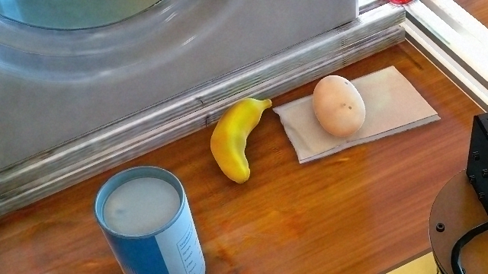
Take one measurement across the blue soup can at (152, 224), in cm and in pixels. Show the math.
Actual size: about 5.9 cm
Edges: (106, 238), (191, 214)
Size in pixels = sqrt((191 - 106)^2 + (238 - 214)^2) = 88 px
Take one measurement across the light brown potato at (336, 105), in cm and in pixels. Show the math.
Actual size: about 4.0 cm
Edges: (317, 118), (358, 93)
Size in pixels = sqrt((358 - 317)^2 + (118 - 93)^2) = 48 px
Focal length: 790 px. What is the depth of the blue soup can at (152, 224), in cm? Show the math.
Depth = focal length * actual size / size in pixels = 790 * 5.9 / 88 = 53.0 cm
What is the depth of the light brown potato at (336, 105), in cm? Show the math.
Depth = focal length * actual size / size in pixels = 790 * 4.0 / 48 = 65.8 cm
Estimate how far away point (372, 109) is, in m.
0.67
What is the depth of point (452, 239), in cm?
40.6
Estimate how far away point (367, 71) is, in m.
0.71
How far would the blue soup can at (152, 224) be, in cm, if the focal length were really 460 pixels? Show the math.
Depth = focal length * actual size / size in pixels = 460 * 5.9 / 88 = 30.8 cm
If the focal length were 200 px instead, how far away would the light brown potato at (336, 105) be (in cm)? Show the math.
Depth = focal length * actual size / size in pixels = 200 * 4.0 / 48 = 16.7 cm
